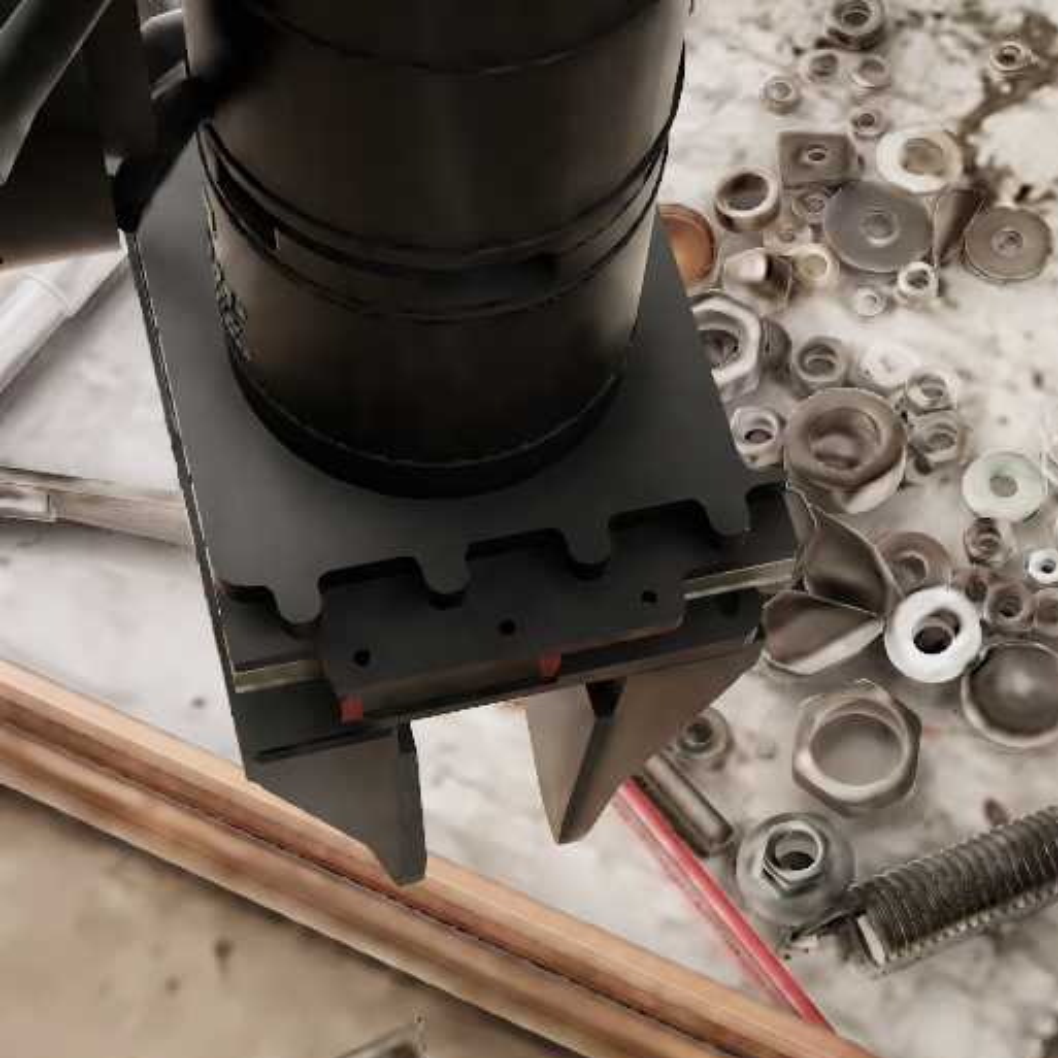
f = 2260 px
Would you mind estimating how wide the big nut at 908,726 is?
25 mm.
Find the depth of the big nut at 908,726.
454 mm.
